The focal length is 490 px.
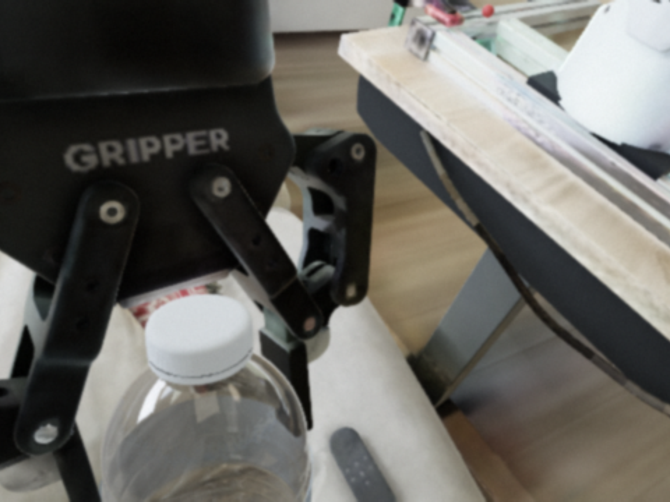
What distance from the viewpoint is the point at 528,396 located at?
114.2 centimetres

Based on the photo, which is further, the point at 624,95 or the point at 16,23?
the point at 624,95

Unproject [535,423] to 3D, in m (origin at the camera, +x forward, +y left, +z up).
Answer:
(1.100, -0.461, -0.396)

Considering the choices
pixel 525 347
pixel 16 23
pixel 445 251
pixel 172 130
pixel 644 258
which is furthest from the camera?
pixel 445 251

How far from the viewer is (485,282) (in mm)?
699

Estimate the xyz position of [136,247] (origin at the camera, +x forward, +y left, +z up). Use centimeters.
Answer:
(12.4, 4.9, 0.1)

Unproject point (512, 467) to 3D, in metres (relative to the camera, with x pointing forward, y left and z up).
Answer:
(1.024, -0.380, -0.462)

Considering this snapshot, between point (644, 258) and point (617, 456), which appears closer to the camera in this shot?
point (644, 258)

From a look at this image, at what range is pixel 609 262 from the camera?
42.7 cm

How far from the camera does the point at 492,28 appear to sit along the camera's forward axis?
2.071ft

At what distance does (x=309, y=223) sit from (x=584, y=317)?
0.426 metres

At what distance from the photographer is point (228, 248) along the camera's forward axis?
0.139 m

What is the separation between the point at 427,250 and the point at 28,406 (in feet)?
4.354

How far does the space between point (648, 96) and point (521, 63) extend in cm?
21.7

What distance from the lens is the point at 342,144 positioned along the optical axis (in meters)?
0.151

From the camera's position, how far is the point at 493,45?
62.8 cm

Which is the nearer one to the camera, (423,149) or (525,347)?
(423,149)

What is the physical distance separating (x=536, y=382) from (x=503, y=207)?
2.624ft

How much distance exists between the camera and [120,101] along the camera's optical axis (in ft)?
0.370

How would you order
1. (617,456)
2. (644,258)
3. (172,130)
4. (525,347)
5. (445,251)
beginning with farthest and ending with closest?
1. (445,251)
2. (525,347)
3. (617,456)
4. (644,258)
5. (172,130)

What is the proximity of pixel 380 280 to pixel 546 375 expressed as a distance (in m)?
0.477

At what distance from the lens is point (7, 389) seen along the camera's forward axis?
0.126 metres

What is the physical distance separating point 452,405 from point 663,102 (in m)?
0.698
